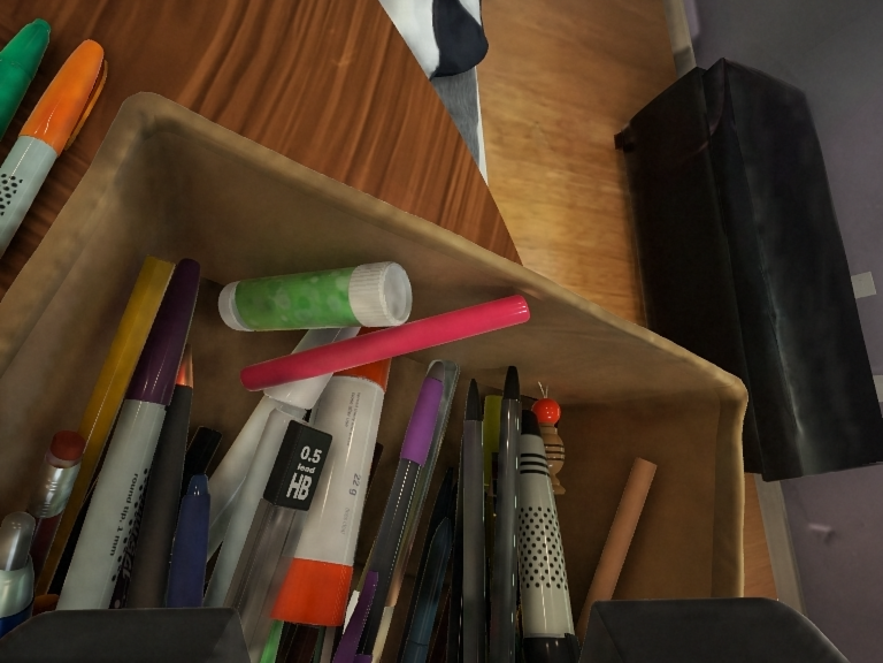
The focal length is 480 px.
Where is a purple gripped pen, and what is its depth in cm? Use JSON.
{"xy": [356, 633], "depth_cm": 14.7}
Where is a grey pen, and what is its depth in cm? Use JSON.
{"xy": [470, 546], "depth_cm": 18.1}
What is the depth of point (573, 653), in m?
0.161
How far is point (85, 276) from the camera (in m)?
0.105
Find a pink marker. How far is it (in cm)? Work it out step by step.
Pixel: (398, 342)
Edge pixels: (241, 381), (527, 306)
Apparent size = √((527 - 241)² + (381 - 306)²) = 296 px
Real size ≈ 9.3 cm
Distance = focal length × real size / apparent size = 480 × 9.3 / 296 = 15.1 cm
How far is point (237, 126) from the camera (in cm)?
21.8
